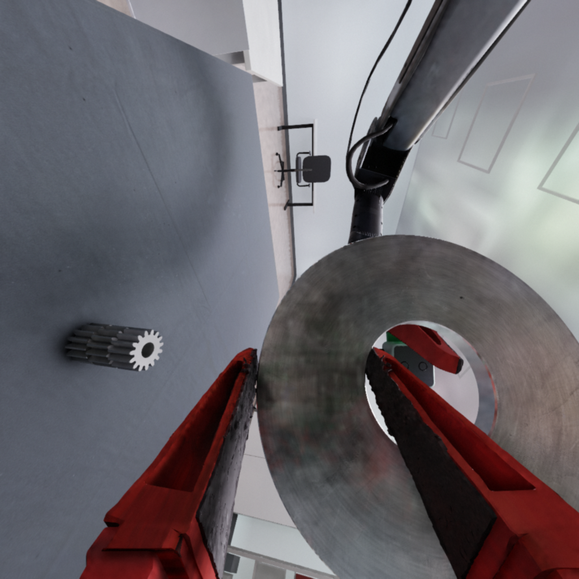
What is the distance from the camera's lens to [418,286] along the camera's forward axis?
0.311ft

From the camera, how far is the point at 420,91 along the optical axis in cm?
29.7

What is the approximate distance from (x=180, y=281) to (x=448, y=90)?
496 mm

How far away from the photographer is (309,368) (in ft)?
0.276

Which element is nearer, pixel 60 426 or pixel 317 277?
pixel 317 277

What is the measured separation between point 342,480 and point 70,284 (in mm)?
288

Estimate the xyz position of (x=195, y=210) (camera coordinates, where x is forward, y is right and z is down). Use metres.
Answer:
(0.403, -0.181, -0.153)

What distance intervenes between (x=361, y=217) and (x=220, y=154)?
35.3cm

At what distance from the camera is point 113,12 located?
0.781 feet

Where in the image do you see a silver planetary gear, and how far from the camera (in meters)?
(98, 354), 0.203 meters

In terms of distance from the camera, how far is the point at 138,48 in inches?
10.60

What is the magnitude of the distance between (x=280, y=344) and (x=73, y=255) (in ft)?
0.846

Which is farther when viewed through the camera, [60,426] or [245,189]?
[245,189]

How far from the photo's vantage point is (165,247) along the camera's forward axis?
0.334 m

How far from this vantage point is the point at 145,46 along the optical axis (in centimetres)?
27.8

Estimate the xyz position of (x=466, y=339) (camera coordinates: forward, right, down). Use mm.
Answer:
(88, 75, 21)

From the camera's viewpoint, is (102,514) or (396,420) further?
(102,514)

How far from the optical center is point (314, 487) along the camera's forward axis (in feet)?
0.237
